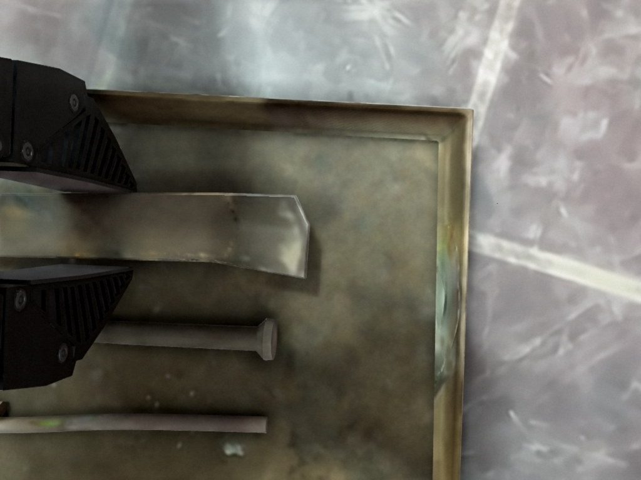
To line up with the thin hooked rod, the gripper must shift right.
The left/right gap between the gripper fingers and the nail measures 54 mm right.
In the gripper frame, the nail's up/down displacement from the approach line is 40 mm down.
